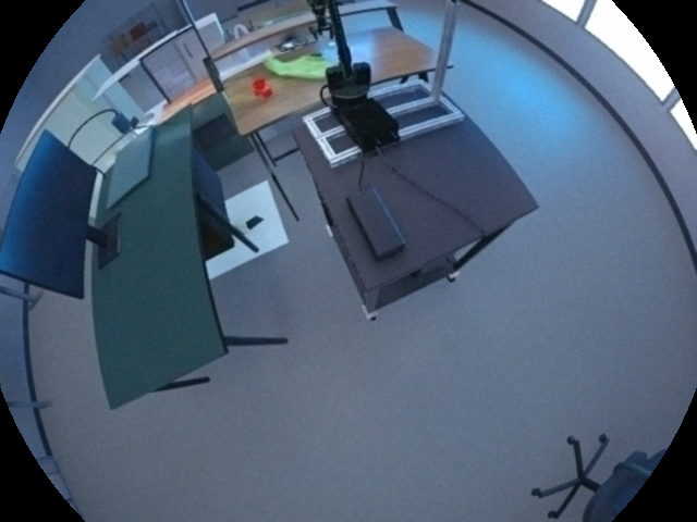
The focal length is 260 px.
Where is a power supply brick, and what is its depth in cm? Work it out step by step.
Pixel: (366, 210)
Opposite edges: (359, 191), (392, 256)
Apparent size = √((392 - 359)² + (256 - 191)²) = 73 px
Actual size ≈ 14.1 cm
Distance = focal length × actual size / apparent size = 260 × 14.1 / 73 = 50.2 cm
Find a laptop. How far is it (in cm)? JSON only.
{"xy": [130, 171], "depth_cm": 73.7}
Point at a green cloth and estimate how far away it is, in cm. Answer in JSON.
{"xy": [304, 64], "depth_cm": 71.7}
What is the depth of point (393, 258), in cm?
47.8
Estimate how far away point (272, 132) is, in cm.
143.7
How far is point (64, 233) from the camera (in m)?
0.439
